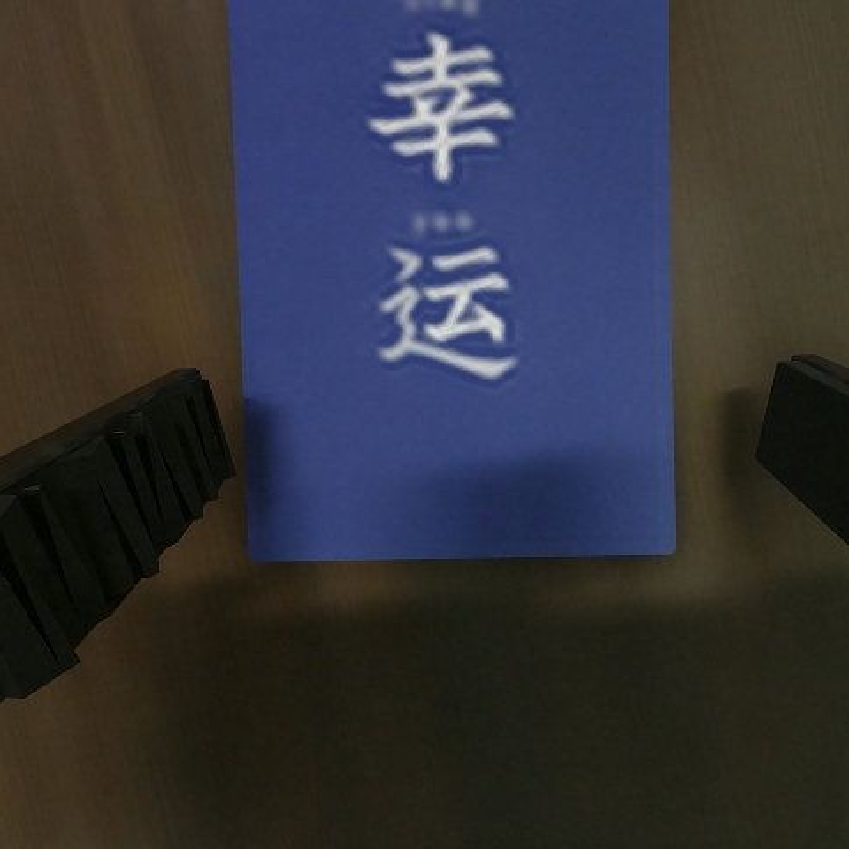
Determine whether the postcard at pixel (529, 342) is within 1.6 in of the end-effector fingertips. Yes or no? Yes
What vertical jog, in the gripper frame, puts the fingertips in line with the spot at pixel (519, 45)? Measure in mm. Up by 65 mm
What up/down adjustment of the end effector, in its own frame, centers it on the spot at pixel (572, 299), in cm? Up by 1.6 cm
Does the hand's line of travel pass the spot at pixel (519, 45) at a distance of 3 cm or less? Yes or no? No
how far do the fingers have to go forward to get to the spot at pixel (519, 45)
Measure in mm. 47 mm
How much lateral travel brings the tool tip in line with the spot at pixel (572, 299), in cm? Right by 1.7 cm
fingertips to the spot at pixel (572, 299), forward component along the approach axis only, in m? 0.026 m
